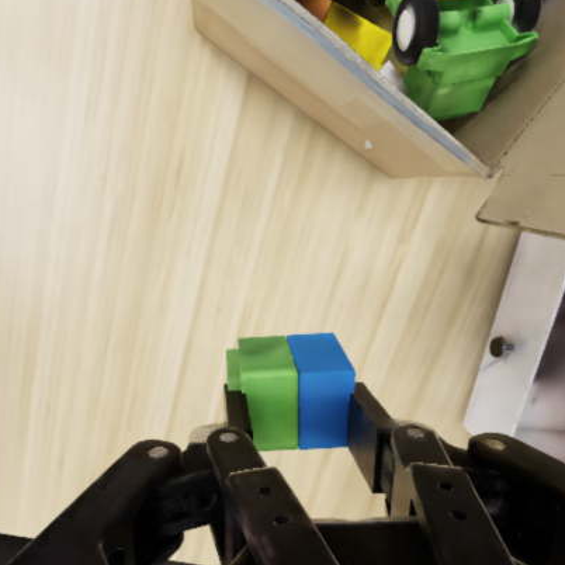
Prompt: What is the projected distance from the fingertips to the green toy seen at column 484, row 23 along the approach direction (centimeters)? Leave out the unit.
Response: 8

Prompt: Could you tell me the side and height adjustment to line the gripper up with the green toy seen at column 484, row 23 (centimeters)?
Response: 10 right, 16 up

